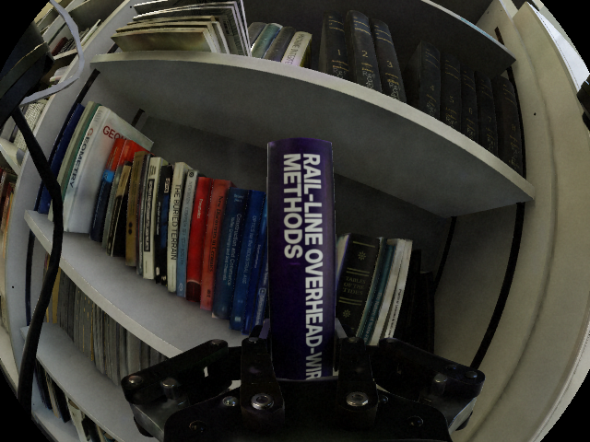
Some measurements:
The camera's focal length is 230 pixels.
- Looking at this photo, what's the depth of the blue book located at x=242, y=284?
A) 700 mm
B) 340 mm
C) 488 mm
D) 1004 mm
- B) 340 mm
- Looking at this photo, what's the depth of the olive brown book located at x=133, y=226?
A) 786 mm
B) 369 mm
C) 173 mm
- B) 369 mm
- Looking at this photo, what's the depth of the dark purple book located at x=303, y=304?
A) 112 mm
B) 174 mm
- A) 112 mm
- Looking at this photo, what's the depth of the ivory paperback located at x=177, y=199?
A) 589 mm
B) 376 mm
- B) 376 mm
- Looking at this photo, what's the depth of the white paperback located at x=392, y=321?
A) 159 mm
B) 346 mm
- B) 346 mm
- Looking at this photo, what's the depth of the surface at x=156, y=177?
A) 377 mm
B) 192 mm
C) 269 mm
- A) 377 mm
